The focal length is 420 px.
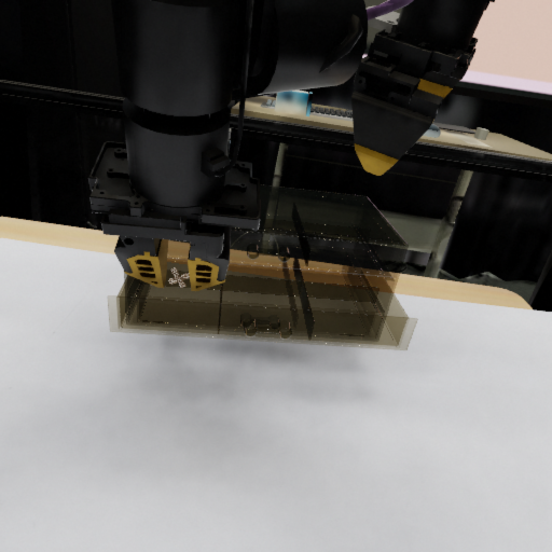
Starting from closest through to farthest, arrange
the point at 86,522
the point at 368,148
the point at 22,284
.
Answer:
1. the point at 86,522
2. the point at 368,148
3. the point at 22,284

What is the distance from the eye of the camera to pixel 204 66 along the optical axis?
191 mm

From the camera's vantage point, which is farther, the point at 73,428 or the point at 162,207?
the point at 73,428

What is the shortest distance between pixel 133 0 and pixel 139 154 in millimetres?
72

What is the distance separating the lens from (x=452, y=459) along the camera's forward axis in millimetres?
291

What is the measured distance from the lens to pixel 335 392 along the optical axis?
0.34 meters

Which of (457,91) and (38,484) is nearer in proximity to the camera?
(38,484)

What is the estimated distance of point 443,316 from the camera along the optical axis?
462 millimetres

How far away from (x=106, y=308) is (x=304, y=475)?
0.24 m

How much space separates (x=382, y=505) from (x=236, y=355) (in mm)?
160

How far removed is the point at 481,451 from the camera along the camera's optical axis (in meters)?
0.30

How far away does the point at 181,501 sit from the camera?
0.24 meters

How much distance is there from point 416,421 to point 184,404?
17.3 cm

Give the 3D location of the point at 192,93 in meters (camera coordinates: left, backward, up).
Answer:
(0.039, -0.197, 0.085)

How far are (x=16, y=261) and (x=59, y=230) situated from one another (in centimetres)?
13.2

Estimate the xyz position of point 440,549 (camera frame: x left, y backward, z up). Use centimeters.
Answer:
(-9.2, -23.6, -15.2)

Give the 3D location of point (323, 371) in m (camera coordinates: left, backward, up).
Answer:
(-0.040, -0.356, -0.080)

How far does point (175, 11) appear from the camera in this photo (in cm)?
17.1

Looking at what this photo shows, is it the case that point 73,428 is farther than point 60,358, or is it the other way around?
point 60,358

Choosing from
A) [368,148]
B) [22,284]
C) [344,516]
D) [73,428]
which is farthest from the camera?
[22,284]

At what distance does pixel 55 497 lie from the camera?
23.3 cm

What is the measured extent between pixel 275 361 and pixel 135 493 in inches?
5.96

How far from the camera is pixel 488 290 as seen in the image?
0.58m
